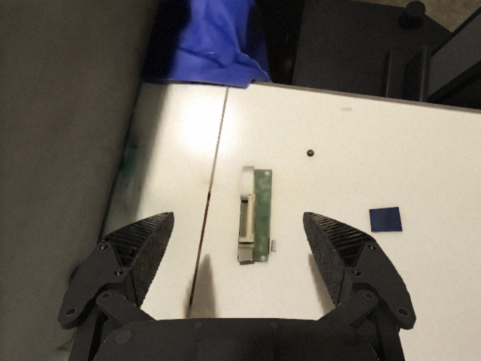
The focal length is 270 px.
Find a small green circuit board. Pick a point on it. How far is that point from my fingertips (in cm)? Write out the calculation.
Where the fingertips would meet: at (238, 204), depth ≈ 21.2 cm
Small green circuit board: at (260, 208), depth ≈ 27.0 cm
Forward = object depth - fingertip depth = 27.0 - 21.2 = 5.8 cm
Right of the fingertips ≈ 2.1 cm
Down from the fingertips ≈ 0.9 cm
Distance = sqrt(forward^2 + right^2 + down^2) = sqrt(5.8^2 + 2.1^2 + 0.9^2) = 6.2 cm
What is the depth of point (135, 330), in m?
0.081
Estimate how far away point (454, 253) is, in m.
0.260
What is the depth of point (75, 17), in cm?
19.3
